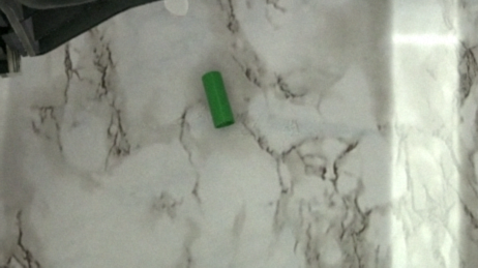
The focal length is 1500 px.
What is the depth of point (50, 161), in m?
0.844
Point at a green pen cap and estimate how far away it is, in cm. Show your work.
Pixel: (218, 89)
Opposite edges: (209, 71), (225, 126)
Size in the image = √((225 − 209)² + (126 − 71)²) = 57 px
Physical size ≈ 3.2 cm
Depth = focal length × physical size ÷ size in the image = 1500 × 3.2 ÷ 57 = 84.2 cm
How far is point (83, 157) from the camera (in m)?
0.845
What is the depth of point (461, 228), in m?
0.836
